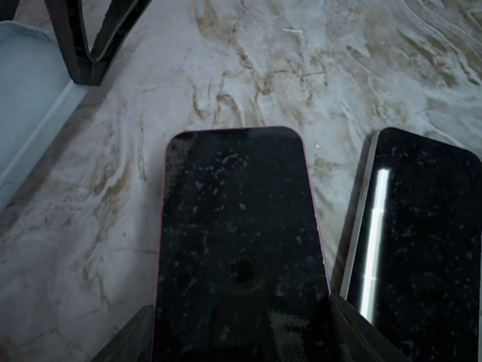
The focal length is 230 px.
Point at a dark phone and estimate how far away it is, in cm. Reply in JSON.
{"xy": [232, 228], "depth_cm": 10.1}
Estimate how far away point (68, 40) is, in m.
0.10
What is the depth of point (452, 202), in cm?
14.2
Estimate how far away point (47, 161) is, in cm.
16.2
